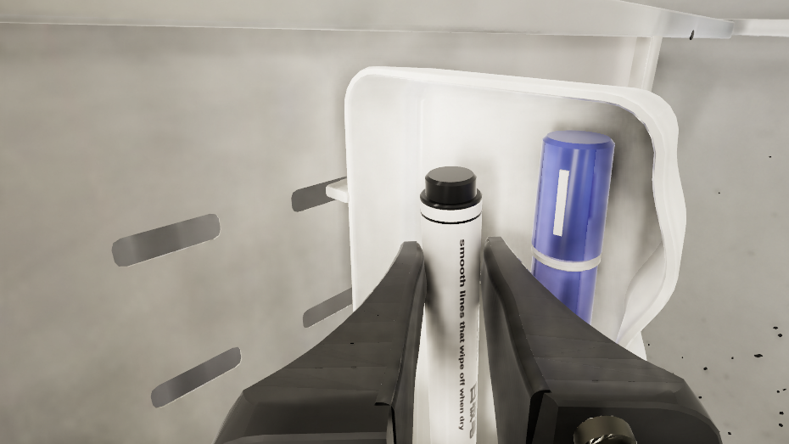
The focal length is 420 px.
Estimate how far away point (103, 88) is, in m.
0.08
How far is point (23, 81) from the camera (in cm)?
7.2
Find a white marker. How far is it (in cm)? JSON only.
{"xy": [439, 210], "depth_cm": 10.7}
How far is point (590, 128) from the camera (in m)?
0.11
